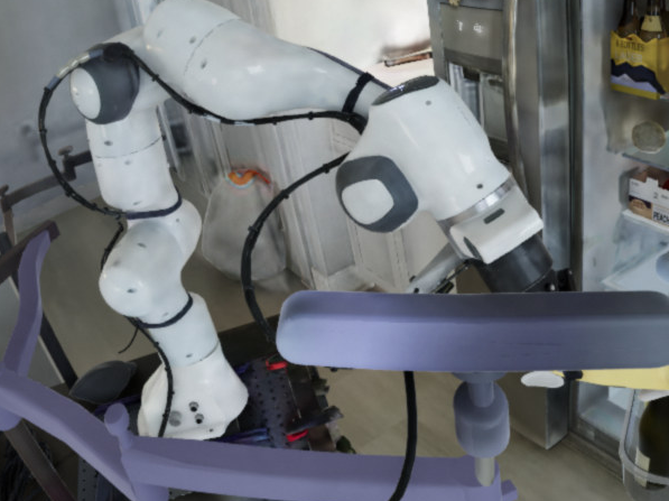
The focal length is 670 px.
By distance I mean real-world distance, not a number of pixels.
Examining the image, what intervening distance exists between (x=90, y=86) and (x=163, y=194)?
24.9cm

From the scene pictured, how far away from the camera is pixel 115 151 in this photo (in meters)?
0.925

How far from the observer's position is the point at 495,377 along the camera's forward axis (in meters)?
0.289

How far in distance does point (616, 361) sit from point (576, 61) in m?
1.261

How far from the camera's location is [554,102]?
4.531 ft

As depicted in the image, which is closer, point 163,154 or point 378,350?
point 378,350

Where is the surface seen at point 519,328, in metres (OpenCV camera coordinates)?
(0.076, 0.032, 0.266)

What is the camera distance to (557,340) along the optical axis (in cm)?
26.4

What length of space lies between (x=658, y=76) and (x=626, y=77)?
0.082m

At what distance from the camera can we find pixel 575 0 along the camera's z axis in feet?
4.255

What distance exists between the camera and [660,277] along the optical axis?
157.3 cm

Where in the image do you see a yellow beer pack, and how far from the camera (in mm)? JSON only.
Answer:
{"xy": [659, 76], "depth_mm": 1295}

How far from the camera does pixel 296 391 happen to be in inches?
51.08

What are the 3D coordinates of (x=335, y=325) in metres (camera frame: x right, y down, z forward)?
(0.000, 0.033, 0.293)

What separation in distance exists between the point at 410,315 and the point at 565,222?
1.365 m

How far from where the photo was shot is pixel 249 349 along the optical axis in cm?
144.3
